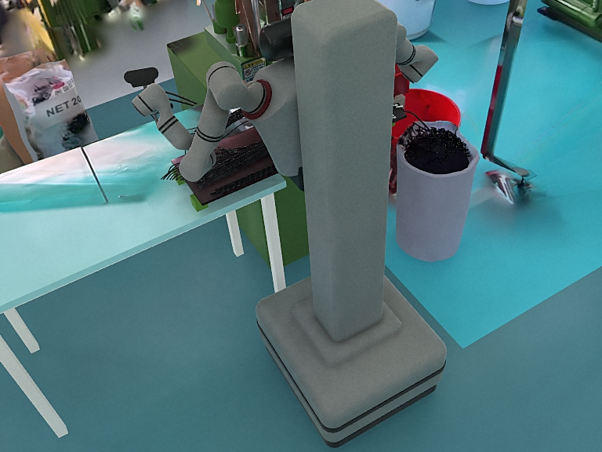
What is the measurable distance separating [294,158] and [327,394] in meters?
0.794

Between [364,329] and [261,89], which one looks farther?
[364,329]

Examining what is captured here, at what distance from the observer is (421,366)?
2092mm

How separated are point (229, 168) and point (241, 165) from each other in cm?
4.1

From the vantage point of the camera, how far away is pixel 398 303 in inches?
88.61

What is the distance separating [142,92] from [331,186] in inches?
22.23

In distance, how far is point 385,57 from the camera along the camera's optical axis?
140.8 cm

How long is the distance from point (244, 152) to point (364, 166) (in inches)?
22.33

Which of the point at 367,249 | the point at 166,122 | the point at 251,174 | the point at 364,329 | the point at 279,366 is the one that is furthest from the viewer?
the point at 279,366

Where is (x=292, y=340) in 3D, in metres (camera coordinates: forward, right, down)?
(2.167, -0.029, 0.399)

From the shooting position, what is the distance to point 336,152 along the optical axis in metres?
1.521

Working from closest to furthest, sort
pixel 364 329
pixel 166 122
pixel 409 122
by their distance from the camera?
pixel 166 122 < pixel 364 329 < pixel 409 122

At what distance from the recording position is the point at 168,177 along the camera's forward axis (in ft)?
6.581

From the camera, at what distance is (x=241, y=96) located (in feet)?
4.994

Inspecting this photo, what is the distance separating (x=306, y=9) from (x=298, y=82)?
0.615 feet

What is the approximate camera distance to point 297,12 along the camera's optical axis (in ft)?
4.508

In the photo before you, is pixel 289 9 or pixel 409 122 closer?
pixel 289 9

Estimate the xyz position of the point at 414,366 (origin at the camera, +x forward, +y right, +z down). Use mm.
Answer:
(2083, 378, 469)

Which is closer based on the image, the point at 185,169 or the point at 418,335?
the point at 185,169

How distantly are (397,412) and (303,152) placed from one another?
1.106 metres

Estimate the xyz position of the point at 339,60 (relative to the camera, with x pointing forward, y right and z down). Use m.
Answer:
(1.346, 0.082, -0.356)

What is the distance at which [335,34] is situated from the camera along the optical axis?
4.264 ft

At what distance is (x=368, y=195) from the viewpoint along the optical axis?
5.544ft
